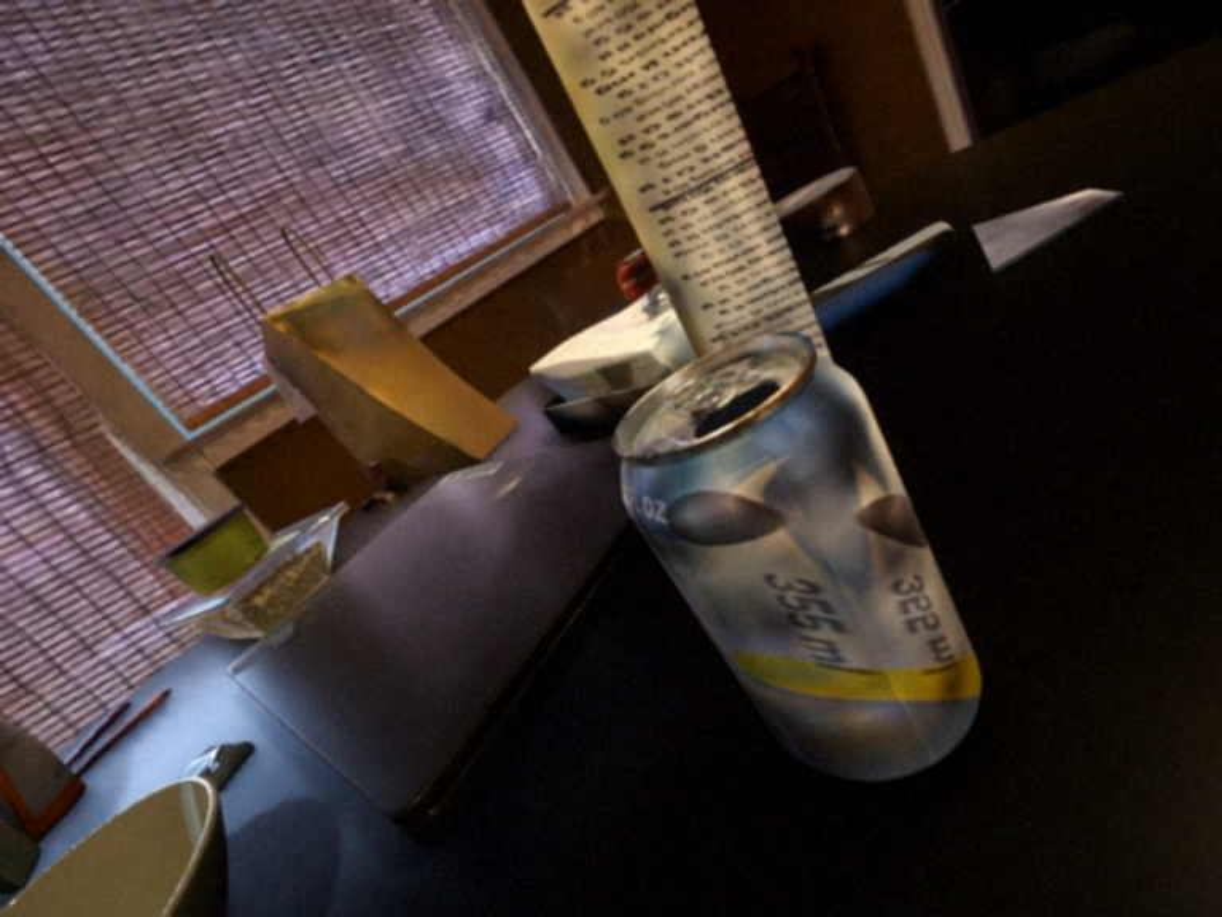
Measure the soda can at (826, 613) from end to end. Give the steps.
Real span ≈ 12.4 cm
Edges: (699, 359), (907, 775)
Apparent span = √((907 − 699)² + (775 − 359)²) = 465 px
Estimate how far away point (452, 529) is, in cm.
47.6
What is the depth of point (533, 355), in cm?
178.3
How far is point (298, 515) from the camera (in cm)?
133.0
